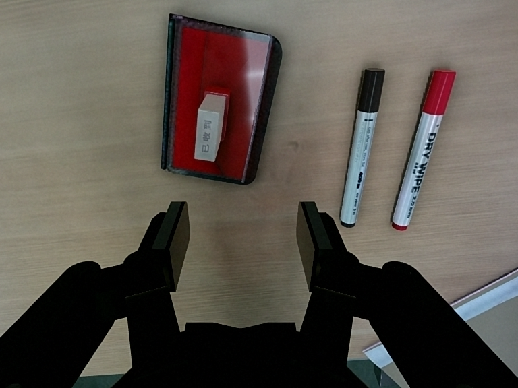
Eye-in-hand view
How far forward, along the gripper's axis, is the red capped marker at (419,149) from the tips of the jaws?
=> 13.4 cm
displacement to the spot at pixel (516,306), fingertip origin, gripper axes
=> 31.5 cm right; 21.2 cm down; 13.7 cm forward
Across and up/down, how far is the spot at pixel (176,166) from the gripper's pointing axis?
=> 6.2 cm left; 3.6 cm down
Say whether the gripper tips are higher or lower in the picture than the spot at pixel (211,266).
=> Higher
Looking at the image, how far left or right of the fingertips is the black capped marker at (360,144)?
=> 9.8 cm right
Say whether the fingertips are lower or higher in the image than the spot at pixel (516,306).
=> Higher
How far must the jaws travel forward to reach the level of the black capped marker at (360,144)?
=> 13.3 cm
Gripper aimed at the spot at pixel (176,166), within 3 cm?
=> Nope
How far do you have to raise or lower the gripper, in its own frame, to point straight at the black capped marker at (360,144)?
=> 1.2 cm down
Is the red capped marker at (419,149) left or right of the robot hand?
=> Right
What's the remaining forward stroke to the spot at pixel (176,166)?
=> 14.1 cm
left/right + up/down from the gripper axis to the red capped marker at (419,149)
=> 15.0 cm right; 1.8 cm down
